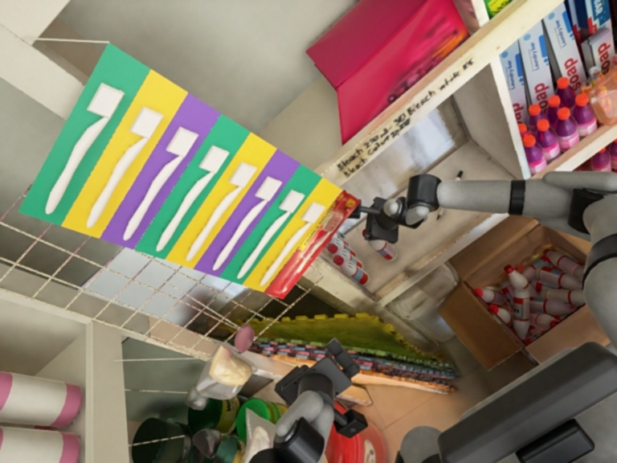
How far back from the lens is the spot at pixel <376, 120> in centimetres? Just the number. -> 68.5
Find the depth of the white bottle at <518, 314>. Use centimetres. Just the number. -> 111.6
Measure how far the spot at pixel <376, 120> and the spot at pixel <447, 159> are from each other. Use centimetres. Just the number. -> 55.0
Let me know the depth of the spot at pixel <481, 75>. Use centimetres. Just the number. -> 76.8
which one is more distant the spot at pixel <495, 217> or the hanging toothbrush packs at <243, 213> -> spot at pixel <495, 217>
